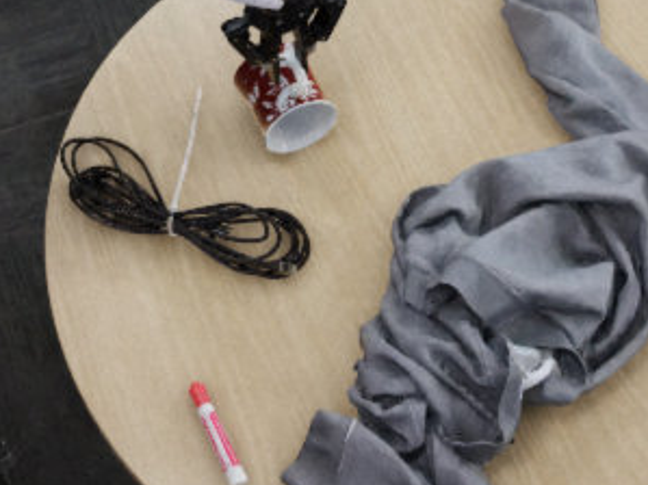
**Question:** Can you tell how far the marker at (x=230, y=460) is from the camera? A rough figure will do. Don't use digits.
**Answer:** one hundred thirty-one centimetres

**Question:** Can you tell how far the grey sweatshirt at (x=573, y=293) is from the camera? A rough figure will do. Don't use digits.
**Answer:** one hundred thirty-five centimetres

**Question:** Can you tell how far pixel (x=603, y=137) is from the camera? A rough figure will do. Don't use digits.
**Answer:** one hundred forty-five centimetres

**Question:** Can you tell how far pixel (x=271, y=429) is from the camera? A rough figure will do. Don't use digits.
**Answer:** one hundred thirty-four centimetres

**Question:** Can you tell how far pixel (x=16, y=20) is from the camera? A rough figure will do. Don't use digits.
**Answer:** two hundred forty-seven centimetres

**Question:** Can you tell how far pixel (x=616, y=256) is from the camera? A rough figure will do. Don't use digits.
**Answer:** one hundred forty centimetres

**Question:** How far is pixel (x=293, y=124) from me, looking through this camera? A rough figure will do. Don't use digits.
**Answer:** one hundred fifty-one centimetres

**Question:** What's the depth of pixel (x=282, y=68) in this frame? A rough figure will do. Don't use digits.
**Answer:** one hundred forty-five centimetres

